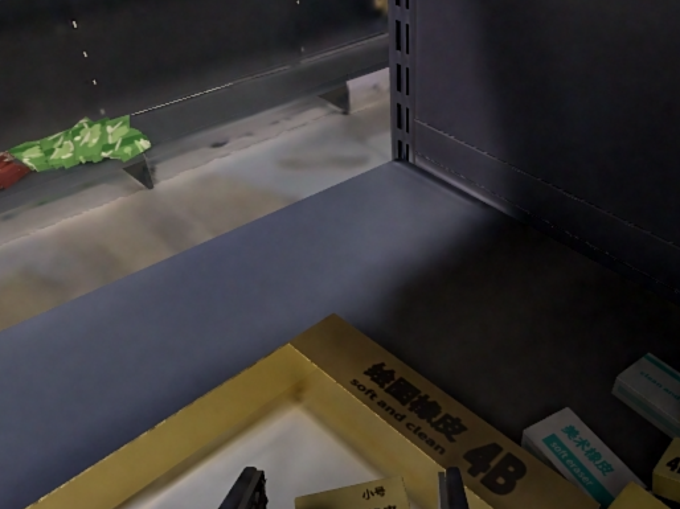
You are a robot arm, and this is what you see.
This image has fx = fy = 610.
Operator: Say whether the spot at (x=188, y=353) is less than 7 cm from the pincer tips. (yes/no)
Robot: no
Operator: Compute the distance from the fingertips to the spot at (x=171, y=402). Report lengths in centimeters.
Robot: 10.4 cm
